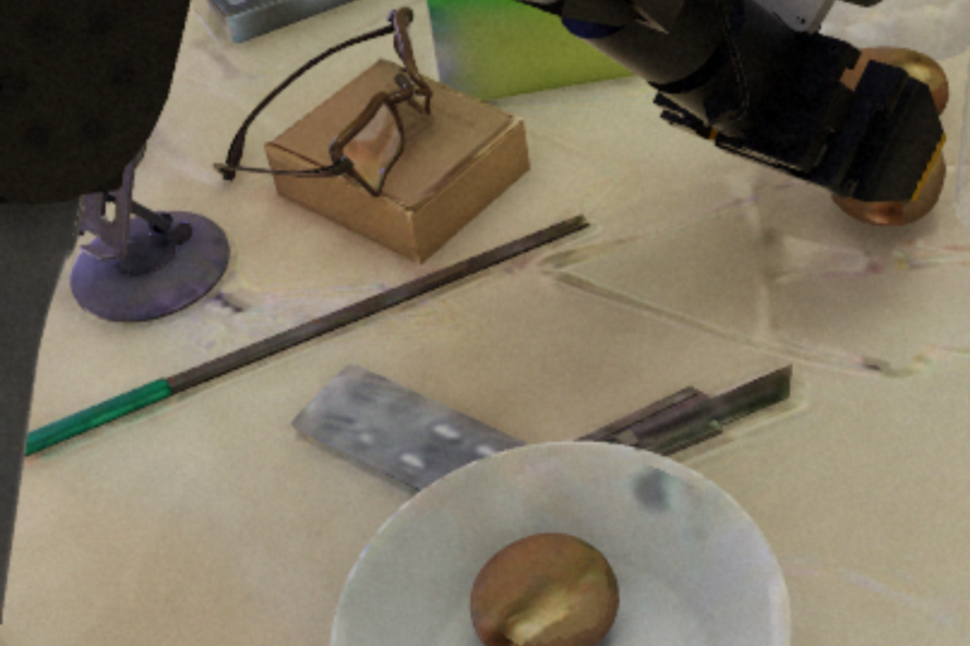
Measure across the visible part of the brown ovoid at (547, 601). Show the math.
Actual size ≈ 5.9 cm
Edges: (470, 601), (618, 601)
Size in the image = 618 - 470 = 148 px
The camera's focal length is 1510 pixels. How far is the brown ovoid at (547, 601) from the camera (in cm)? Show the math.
Distance from the camera = focal length * actual size / size in the image = 1510 * 5.9 / 148 = 60.2 cm
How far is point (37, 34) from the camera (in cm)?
33.8
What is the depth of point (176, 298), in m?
0.782
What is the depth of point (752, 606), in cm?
58.7
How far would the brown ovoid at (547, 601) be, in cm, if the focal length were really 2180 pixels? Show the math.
Distance from the camera = focal length * actual size / size in the image = 2180 * 5.9 / 148 = 86.9 cm
